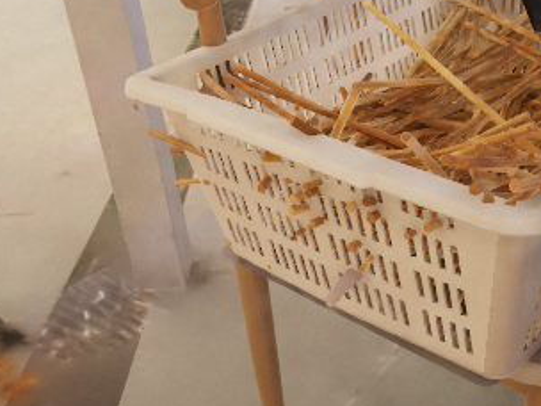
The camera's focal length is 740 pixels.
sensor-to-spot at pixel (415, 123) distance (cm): 73
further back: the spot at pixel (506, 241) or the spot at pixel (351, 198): spot at pixel (351, 198)
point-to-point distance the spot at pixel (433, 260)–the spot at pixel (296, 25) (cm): 34
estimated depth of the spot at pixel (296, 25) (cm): 75
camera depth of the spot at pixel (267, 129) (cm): 52
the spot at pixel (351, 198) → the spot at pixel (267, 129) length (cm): 8
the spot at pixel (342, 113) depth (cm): 52
